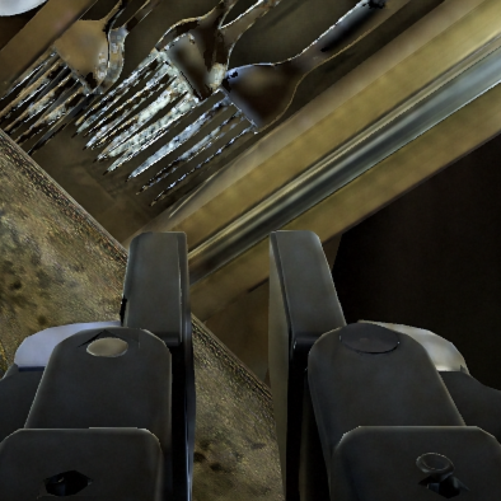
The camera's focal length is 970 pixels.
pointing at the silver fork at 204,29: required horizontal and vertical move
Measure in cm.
Left by 0.3 cm; up by 0.8 cm.
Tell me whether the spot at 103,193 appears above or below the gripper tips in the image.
Above.
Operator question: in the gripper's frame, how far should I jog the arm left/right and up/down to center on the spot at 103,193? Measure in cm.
Left by 4.5 cm; down by 6.5 cm.
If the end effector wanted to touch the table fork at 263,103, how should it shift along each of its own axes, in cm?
Right by 2.0 cm; down by 2.0 cm; forward by 22.6 cm.
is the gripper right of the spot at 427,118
No.
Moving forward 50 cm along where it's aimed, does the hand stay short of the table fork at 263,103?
No.
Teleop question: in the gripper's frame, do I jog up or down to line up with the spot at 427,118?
Down.
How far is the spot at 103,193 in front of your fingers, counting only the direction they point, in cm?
About 26.0 cm.
